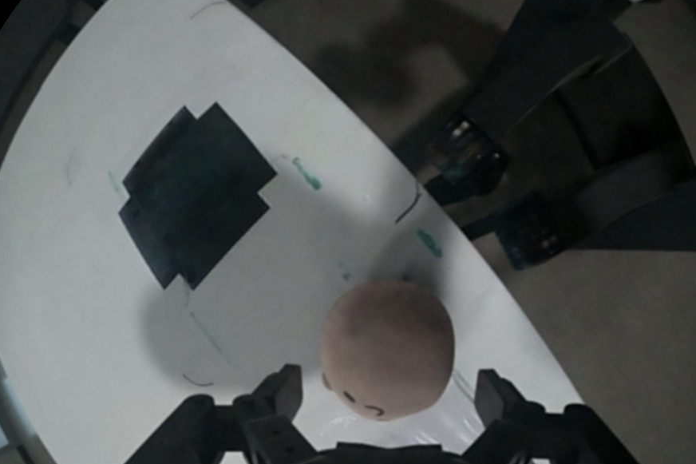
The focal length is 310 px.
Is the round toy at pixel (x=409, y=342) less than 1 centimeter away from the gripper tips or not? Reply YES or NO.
NO
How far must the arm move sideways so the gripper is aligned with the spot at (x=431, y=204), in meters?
right 0.032 meters
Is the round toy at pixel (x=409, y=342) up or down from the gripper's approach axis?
up
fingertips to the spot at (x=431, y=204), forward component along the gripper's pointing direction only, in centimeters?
9.6 centimeters
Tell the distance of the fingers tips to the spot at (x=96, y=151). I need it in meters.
0.396 meters
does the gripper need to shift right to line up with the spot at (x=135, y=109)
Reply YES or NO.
NO
